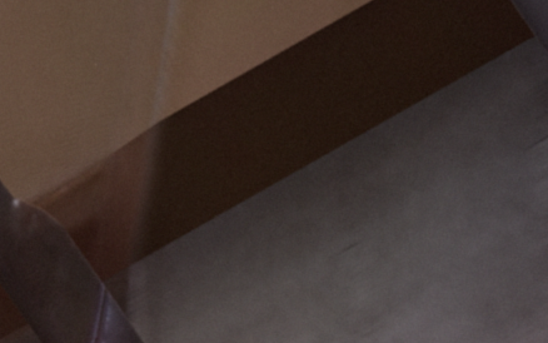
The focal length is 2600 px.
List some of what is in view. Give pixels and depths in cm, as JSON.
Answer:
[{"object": "dark bottle", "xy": [50, 262], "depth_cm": 192.2}]

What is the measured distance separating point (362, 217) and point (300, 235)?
0.198 ft

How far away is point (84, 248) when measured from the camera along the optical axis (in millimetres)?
2195

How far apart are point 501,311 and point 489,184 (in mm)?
197

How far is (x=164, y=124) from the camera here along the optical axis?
2.155 metres

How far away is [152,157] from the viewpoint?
85.26 inches

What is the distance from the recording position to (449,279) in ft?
6.085

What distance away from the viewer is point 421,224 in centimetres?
195.7

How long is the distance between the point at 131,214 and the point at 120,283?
0.192 ft

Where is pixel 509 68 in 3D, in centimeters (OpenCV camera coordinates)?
(19.1, -8.4, 211.3)

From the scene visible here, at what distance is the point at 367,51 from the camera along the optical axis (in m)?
2.139

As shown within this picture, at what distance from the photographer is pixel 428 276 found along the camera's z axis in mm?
1878

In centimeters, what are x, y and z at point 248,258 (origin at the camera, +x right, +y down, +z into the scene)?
(-2.1, 7.0, 208.0)

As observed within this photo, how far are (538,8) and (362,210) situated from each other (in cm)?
49.0

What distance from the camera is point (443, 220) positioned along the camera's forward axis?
1941mm
